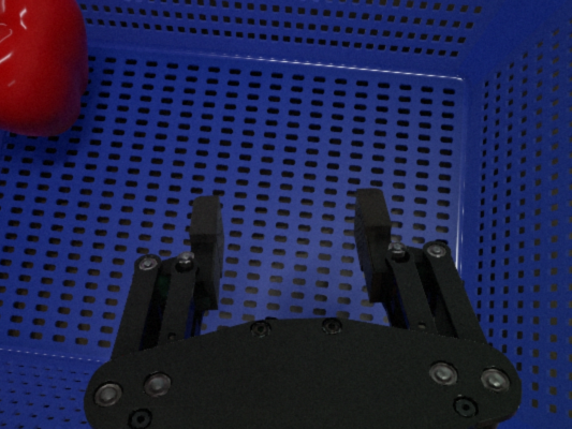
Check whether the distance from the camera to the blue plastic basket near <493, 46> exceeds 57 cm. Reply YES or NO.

NO.

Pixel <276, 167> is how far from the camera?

Approx. 31.6 cm.

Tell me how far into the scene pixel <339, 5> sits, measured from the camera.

Approx. 29.2 cm.

